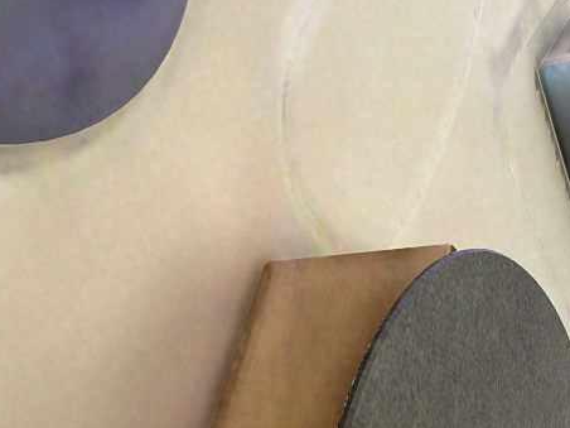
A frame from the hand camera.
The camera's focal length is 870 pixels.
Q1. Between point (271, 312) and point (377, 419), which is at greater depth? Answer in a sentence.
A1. Point (271, 312) is more distant.

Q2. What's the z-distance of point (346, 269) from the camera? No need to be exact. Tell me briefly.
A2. 14 cm, roughly.

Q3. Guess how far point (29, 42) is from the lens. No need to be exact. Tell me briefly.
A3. Looks like 11 cm.

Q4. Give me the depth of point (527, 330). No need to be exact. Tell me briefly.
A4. Depth: 14 cm.

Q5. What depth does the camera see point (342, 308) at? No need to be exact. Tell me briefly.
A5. Around 13 cm.

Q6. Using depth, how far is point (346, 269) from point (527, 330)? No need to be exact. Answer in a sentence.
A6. My estimate is 3 cm.

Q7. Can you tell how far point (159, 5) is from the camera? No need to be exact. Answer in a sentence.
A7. It's roughly 13 cm from the lens.

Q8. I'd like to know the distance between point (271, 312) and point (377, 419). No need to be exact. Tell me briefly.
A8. 4 cm

